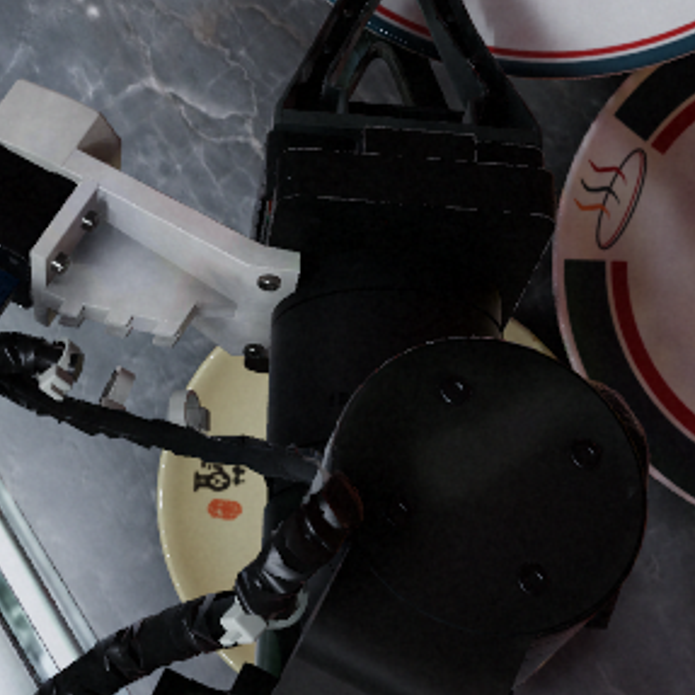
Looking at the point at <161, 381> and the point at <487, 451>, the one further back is the point at <161, 381>.
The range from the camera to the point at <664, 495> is 611 mm.
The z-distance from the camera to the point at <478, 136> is 419 mm.
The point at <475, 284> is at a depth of 420 mm.
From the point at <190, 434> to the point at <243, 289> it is 47 mm.
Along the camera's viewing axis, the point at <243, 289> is 420 mm out.
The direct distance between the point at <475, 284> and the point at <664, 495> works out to 216 mm.
